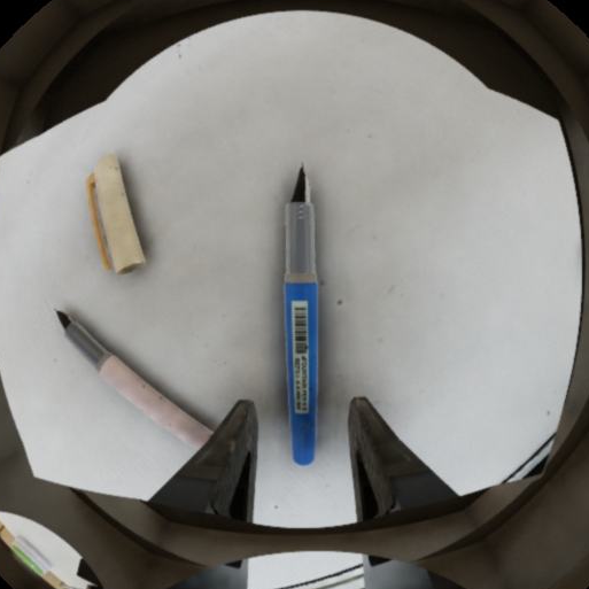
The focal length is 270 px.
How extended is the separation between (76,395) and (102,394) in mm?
24

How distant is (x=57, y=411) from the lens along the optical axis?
0.117 metres

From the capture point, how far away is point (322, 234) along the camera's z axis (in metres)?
0.104

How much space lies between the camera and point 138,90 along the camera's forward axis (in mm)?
98

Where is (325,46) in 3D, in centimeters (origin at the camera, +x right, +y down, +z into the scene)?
(1.4, -12.0, 9.4)

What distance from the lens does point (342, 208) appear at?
0.103m

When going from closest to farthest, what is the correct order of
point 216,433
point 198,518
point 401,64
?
point 198,518 → point 216,433 → point 401,64

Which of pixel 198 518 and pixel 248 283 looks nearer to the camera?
pixel 198 518

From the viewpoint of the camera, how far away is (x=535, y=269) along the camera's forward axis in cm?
10.1

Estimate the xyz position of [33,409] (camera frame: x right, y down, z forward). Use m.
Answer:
(-0.185, 0.076, 0.119)

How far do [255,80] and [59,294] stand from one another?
144mm

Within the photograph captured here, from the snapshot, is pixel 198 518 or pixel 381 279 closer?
pixel 198 518

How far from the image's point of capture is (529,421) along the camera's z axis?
0.358 feet

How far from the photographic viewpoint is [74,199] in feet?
0.344

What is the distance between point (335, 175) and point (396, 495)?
0.107 meters

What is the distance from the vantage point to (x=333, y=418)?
111 millimetres

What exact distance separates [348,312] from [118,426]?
13.3cm
